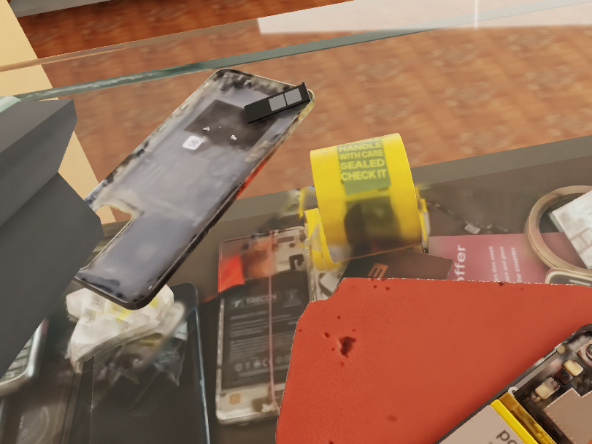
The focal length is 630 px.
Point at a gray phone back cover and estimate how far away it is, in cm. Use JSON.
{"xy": [174, 214], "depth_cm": 33.0}
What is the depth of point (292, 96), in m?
0.38
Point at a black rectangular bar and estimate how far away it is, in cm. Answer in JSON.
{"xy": [298, 96], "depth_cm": 37.4}
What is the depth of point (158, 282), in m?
0.29
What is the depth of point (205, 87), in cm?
39.4
